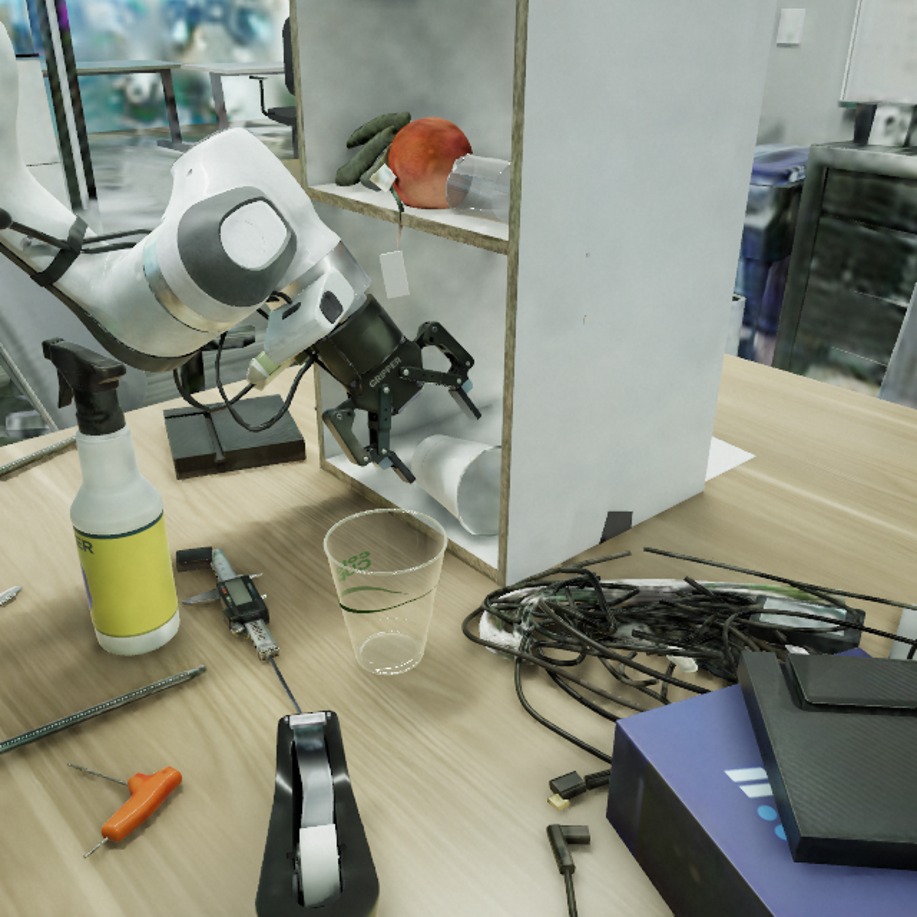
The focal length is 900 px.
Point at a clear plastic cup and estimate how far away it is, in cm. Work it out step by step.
Location: (401, 566)
Edges: (376, 510), (418, 661)
Apparent span = √((418 − 376)² + (661 − 510)²) = 157 px
Actual span ≈ 12.6 cm
Depth = focal length × actual span / apparent span = 900 × 12.6 / 157 = 72.2 cm
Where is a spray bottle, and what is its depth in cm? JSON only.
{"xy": [118, 515], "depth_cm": 67.7}
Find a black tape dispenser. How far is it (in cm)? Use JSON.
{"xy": [315, 880], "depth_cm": 48.2}
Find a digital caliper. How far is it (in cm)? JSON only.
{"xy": [245, 621], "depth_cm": 75.9}
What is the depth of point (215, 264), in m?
0.671
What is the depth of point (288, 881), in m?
0.476
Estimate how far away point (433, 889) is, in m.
0.542
